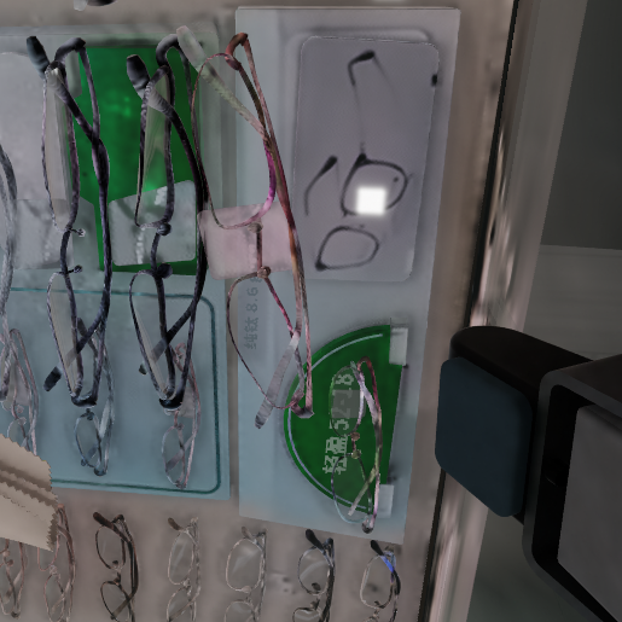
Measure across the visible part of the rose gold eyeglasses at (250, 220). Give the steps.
Actual size ≈ 3.3 cm
Opposite edges: (200, 231), (292, 211)
Size in pixels = √((292 - 200)² + (231 - 211)²) = 94 px
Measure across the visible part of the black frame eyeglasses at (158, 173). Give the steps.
Actual size ≈ 11.8 cm
Opposite edges: (158, 43), (158, 395)
Size in pixels = 395 - 43 = 352 px
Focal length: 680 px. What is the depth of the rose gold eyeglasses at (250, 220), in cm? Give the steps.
Depth = focal length × actual size / size in pixels = 680 × 3.3 / 94 = 23.9 cm
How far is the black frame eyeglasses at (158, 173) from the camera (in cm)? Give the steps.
Depth = focal length × actual size / size in pixels = 680 × 11.8 / 352 = 22.8 cm
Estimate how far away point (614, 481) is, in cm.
9.0
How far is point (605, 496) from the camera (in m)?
0.091
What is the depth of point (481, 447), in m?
0.110
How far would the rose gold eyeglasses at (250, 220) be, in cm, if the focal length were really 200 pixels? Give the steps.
Depth = focal length × actual size / size in pixels = 200 × 3.3 / 94 = 7.0 cm
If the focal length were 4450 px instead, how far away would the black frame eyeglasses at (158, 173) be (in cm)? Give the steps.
Depth = focal length × actual size / size in pixels = 4450 × 11.8 / 352 = 149.2 cm
